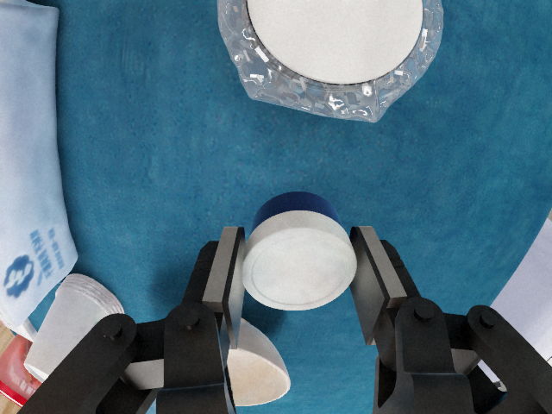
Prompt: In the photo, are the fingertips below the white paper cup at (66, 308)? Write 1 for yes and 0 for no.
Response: 0.

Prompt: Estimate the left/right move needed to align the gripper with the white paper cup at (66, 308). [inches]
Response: Close to 7.3 in left.

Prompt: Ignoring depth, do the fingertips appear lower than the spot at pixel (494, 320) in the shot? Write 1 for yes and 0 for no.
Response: 0.

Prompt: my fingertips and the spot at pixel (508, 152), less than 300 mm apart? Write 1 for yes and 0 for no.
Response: 1

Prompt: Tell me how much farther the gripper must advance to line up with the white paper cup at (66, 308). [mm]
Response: 40 mm more.

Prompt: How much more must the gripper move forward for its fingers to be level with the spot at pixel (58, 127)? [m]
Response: Looks like 0.077 m.

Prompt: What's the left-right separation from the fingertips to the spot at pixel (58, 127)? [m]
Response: Just about 0.157 m left.

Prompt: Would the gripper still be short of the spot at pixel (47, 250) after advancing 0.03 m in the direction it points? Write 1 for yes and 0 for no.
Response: 1

